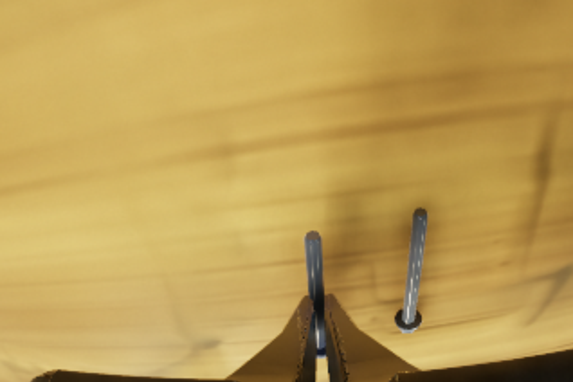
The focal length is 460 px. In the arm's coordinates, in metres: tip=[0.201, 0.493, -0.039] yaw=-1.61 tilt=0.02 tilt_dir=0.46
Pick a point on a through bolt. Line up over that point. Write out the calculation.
Through bolt: pixel (408, 314)
Spot straight below the gripper: (316, 257)
Error right in the image ≈ 0.032 m
Error up in the image ≈ -0.027 m
Image right, in the arm's axes = (cos(yaw), sin(yaw)) = (cos(-1.61), sin(-1.61)) = (-0.039, -0.999)
Image up, in the arm's axes = (-sin(yaw), cos(yaw)) = (0.999, -0.039)
Move = error right × image right + error up × image up = 0.032 × (-0.039, -0.999) + (-0.027) × (0.999, -0.039) = (-0.028, -0.031) m
Target = tip + move = (0.201, 0.493) + (-0.028, -0.031) = (0.173, 0.462) m
Length of the move = √((-0.028)² + (-0.031)²) = 0.042 m
Lined up before moving (within 0.02 m)? 0.042 ≥ 0.02, so no
